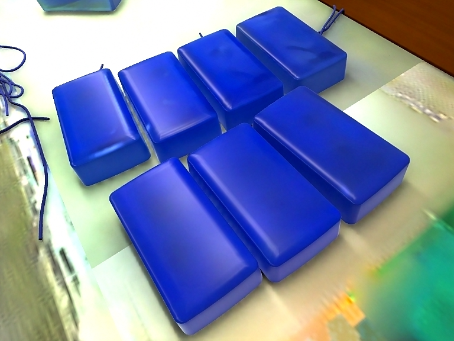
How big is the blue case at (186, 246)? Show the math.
True size ≈ 14.0 cm
Opposite edges: (139, 175), (228, 309)
Apparent size = √((228 - 139)² + (309 - 175)²) = 161 px
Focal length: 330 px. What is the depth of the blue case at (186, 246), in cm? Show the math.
Depth = focal length · true size / apparent size = 330 · 14.0 / 161 = 28.7 cm
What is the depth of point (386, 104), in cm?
36.7
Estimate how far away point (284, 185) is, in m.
0.283
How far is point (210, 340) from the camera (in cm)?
25.2
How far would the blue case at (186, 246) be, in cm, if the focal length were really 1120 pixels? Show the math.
Depth = focal length · true size / apparent size = 1120 · 14.0 / 161 = 97.4 cm
